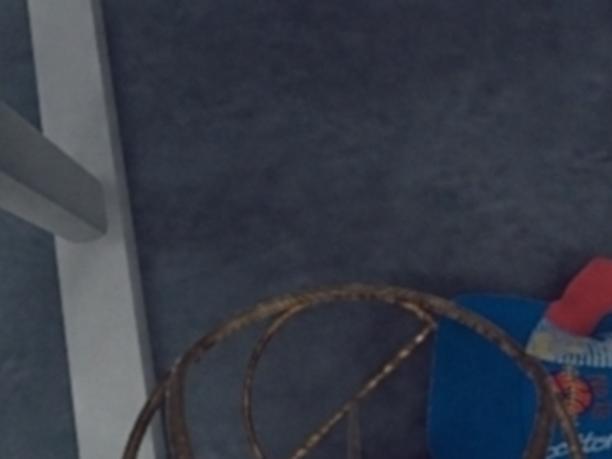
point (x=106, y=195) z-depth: 456 mm.
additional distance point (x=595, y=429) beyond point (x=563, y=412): 139 mm.
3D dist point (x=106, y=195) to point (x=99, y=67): 128 mm.
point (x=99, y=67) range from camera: 501 mm.
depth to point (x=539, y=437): 105 mm.
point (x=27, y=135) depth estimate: 361 mm.
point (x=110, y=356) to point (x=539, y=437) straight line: 375 mm.
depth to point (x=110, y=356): 409 mm.
